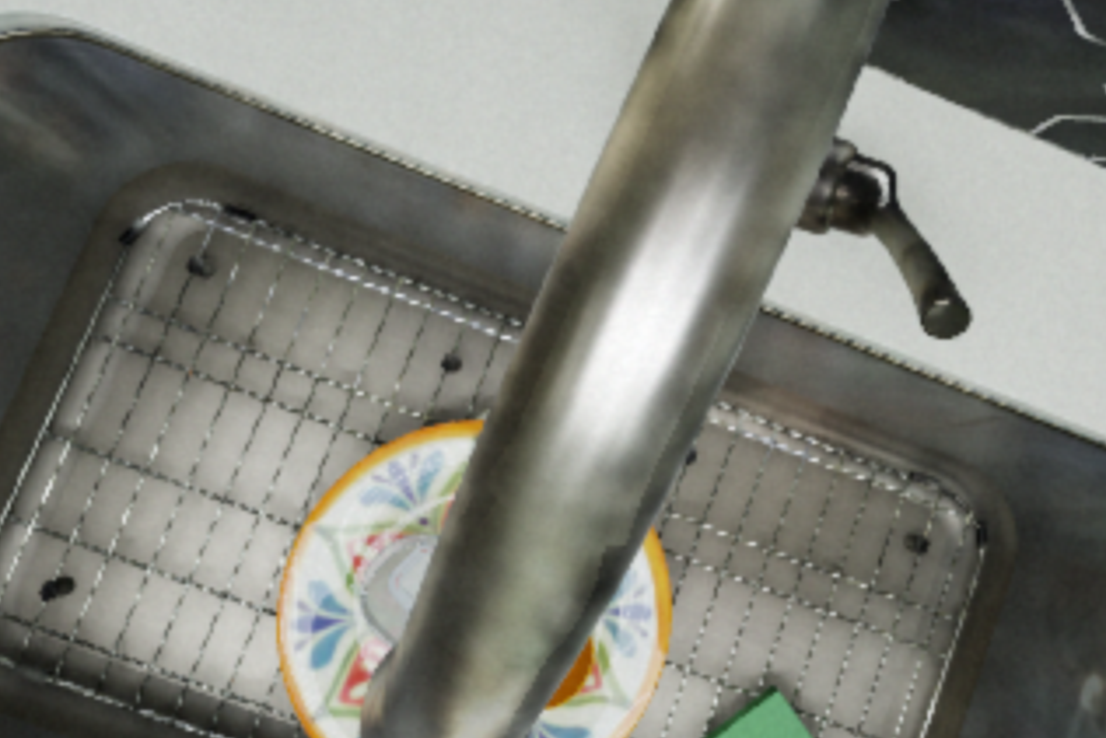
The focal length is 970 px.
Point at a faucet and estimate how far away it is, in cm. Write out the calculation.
Position in the image: (582, 375)
Opposite edges: (581, 195), (769, 281)
Apparent size = √((769 - 581)² + (281 - 195)²) = 207 px
Real size ≈ 2.4 cm
Distance from the camera = focal length × real size / apparent size = 970 × 2.4 / 207 = 11.2 cm
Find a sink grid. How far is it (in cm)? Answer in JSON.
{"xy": [201, 264], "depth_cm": 67.4}
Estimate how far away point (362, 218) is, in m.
0.668
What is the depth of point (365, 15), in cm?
48.2
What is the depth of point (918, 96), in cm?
51.2
